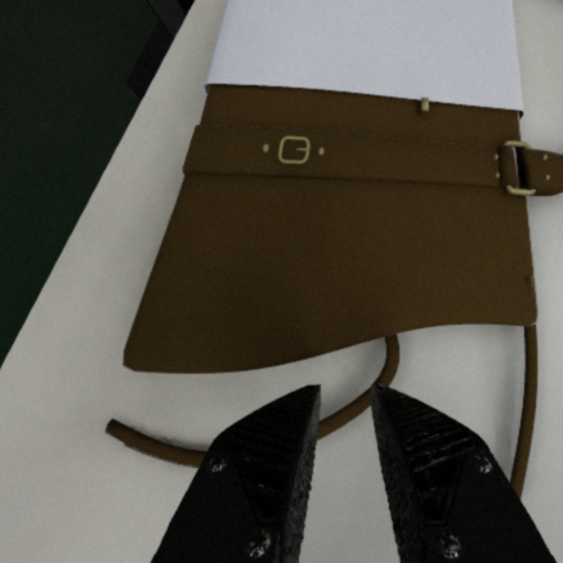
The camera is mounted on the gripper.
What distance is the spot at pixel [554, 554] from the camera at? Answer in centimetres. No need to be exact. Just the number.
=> 17
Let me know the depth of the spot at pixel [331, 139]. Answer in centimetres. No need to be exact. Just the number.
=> 15
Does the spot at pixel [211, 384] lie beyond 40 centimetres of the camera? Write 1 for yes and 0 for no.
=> 0
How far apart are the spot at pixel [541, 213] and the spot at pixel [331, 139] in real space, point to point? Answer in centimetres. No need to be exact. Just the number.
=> 16
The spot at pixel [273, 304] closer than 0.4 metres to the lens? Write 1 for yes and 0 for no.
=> 1
